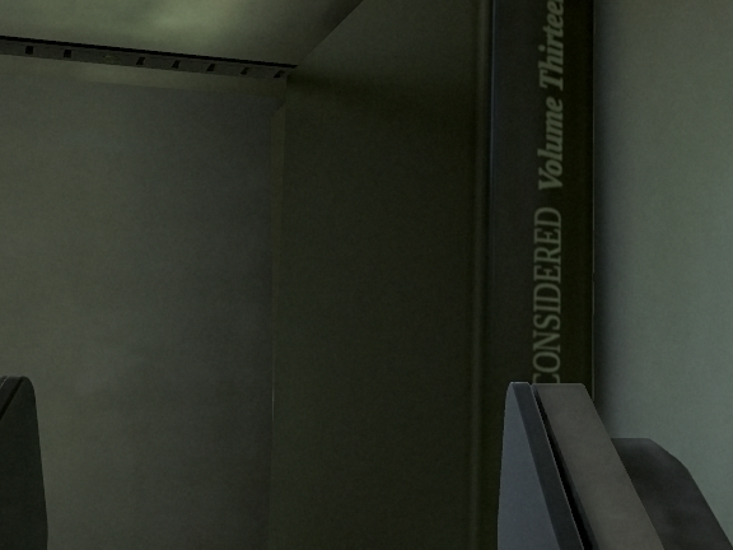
Please compare the spot at pixel (479,65) and the spot at pixel (387,201) and say which is nearer to the camera. Return JSON. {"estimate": "spot at pixel (479,65)"}
Can you tell how far the spot at pixel (64,55) is from the camera in mm? Return JSON. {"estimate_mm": 403}
Check if the spot at pixel (353,358) is closer to camera than the spot at pixel (303,306). Return JSON. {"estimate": true}
How far off is the spot at pixel (454,223) from whoever took this picture in mm? Return JSON. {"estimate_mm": 217}
